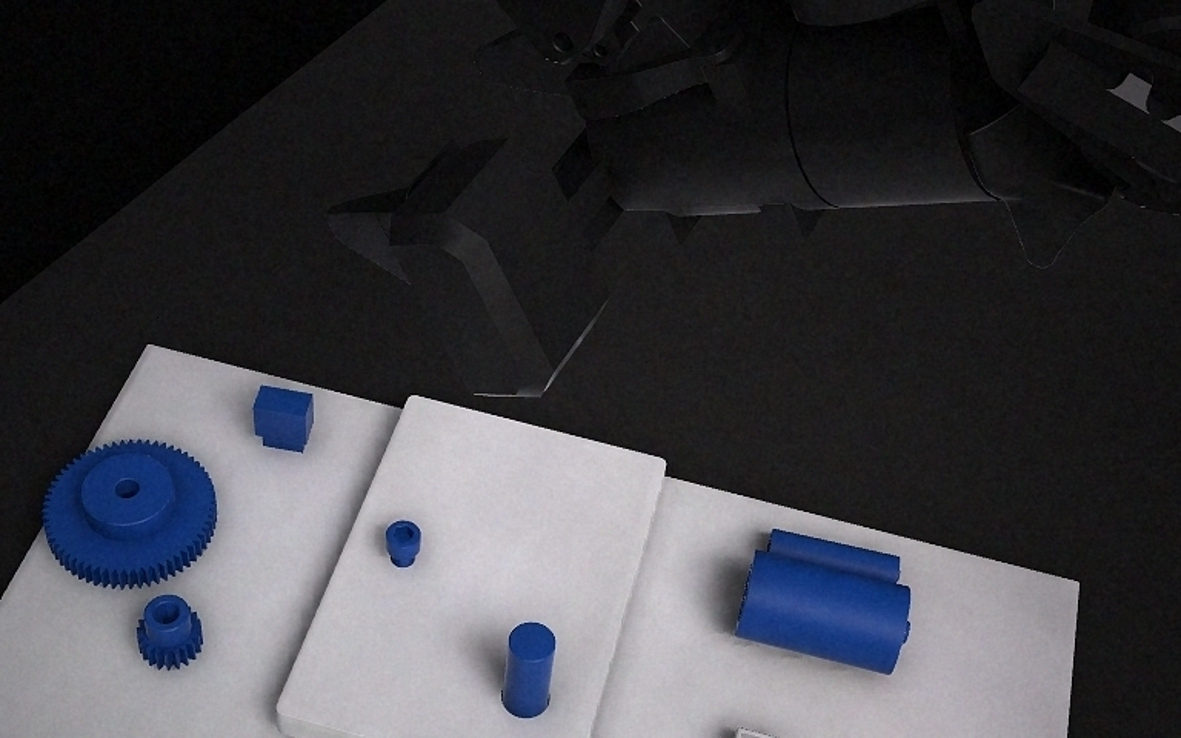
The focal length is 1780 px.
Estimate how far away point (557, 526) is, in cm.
67.1
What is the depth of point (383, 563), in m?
0.65
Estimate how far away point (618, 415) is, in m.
0.73
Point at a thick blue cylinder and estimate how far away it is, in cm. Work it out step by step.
Pixel: (820, 620)
Endpoints: (744, 592), (908, 633)
Span in the image = √((908 - 744)² + (633 - 592)²) = 169 px
Actual span ≈ 6.0 cm
Depth = focal length × actual span / span in the image = 1780 × 6.0 / 169 = 63.2 cm
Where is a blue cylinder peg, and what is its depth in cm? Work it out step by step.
Pixel: (526, 641)
Endpoints: (506, 667), (551, 672)
Span in the image = √((551 - 506)² + (672 - 667)²) = 45 px
Actual span ≈ 1.6 cm
Depth = focal length × actual span / span in the image = 1780 × 1.6 / 45 = 63.3 cm
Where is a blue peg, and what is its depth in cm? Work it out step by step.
Pixel: (285, 414)
Endpoints: (253, 414), (312, 424)
Span in the image = √((312 - 253)² + (424 - 414)²) = 60 px
Actual span ≈ 2.3 cm
Depth = focal length × actual span / span in the image = 1780 × 2.3 / 60 = 68.2 cm
